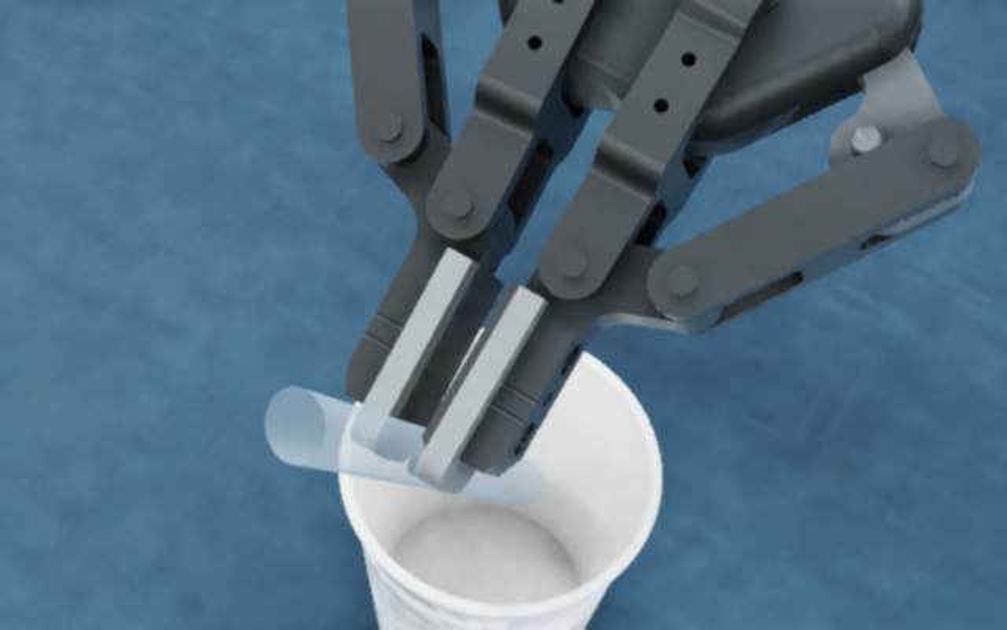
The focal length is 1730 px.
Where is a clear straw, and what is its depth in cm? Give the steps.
Position in the image: (309, 441)
Edge pixels: (346, 473), (359, 406)
Size in pixels = √((359 − 346)² + (473 − 406)²) = 68 px
Physical size ≈ 1.0 cm
Depth = focal length × physical size ÷ size in pixels = 1730 × 1.0 ÷ 68 = 25.4 cm
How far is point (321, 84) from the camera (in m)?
0.556
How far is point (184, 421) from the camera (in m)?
0.486
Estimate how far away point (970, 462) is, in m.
0.498
